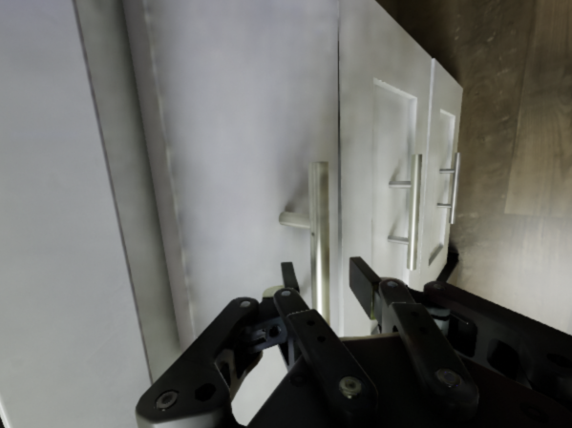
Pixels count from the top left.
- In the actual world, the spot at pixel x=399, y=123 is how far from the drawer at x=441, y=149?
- 272 mm
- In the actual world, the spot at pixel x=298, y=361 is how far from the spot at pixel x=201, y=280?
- 72 mm
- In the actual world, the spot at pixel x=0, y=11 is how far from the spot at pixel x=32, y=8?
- 7 mm
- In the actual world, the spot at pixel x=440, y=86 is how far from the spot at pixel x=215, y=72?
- 477 mm
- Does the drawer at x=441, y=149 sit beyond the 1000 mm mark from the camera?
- no
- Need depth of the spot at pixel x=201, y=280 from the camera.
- 133 mm
